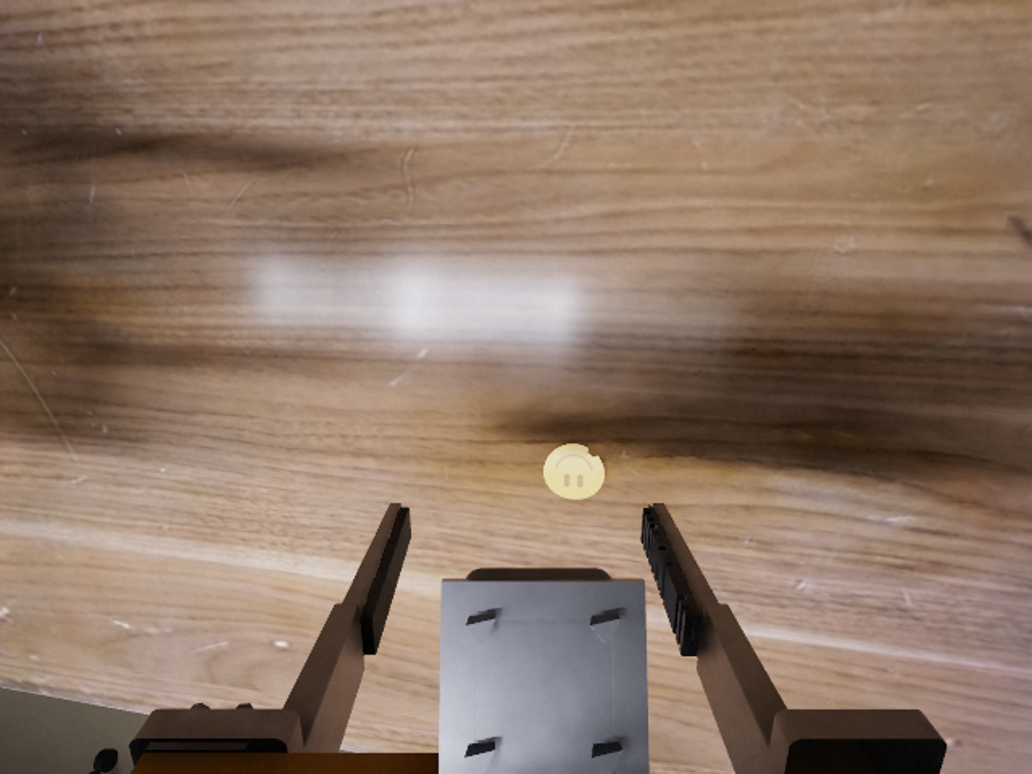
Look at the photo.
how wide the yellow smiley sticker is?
about 25 millimeters
